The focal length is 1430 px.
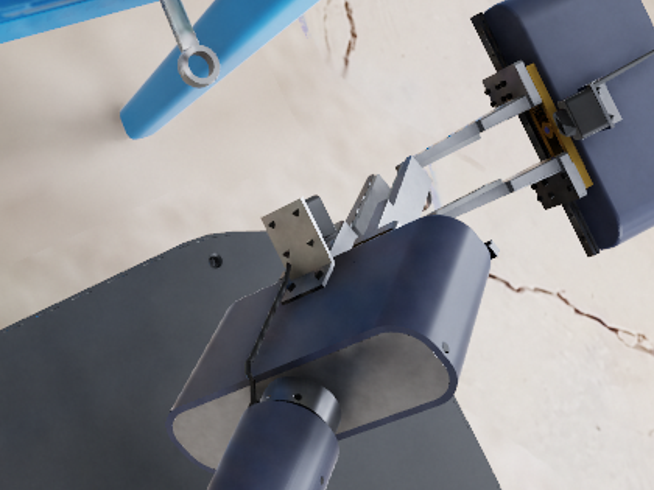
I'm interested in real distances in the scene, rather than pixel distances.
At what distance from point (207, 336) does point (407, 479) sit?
0.691 ft

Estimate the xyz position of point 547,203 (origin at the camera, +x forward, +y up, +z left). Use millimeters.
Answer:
(854, 25, -130)

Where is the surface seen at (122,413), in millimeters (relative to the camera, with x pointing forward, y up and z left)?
(1092, -129, 157)

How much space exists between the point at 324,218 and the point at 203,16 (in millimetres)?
663

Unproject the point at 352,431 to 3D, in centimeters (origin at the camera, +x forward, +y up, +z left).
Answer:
(65.3, -8.5, -1.2)

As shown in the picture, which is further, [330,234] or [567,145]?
[567,145]

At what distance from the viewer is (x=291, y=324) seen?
0.668m

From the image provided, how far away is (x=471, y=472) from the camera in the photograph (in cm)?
122.7

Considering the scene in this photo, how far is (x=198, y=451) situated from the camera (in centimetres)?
69.5

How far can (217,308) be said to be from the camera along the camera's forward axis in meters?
1.147

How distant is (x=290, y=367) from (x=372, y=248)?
76mm

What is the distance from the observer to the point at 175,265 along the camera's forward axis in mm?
1137

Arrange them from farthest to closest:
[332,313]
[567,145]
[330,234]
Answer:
1. [567,145]
2. [330,234]
3. [332,313]

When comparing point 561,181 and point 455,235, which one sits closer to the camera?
point 455,235

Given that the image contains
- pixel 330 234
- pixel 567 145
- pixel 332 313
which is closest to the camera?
pixel 332 313

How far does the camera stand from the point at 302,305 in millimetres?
677

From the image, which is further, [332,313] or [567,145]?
[567,145]

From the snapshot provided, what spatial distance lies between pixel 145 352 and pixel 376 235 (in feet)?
1.491

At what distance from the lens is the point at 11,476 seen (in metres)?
1.043

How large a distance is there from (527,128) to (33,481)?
1.504 feet

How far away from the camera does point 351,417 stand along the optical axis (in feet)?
2.124

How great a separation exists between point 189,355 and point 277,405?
51.4 cm

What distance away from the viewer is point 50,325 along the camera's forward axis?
42.48 inches
